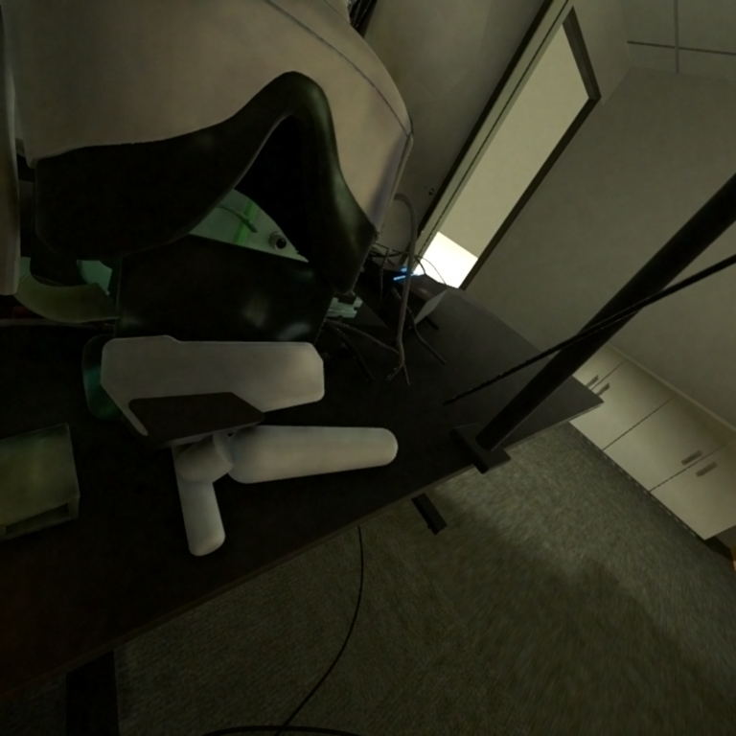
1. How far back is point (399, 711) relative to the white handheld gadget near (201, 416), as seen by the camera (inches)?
About 22.5 inches further away.
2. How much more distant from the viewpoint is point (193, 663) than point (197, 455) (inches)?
My estimate is 18.5 inches.
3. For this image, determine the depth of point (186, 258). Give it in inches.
Its depth is about 6.4 inches.
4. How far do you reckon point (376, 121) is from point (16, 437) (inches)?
It's about 8.9 inches.
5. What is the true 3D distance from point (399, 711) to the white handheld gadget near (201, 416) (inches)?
Around 38.9 inches, point to point.
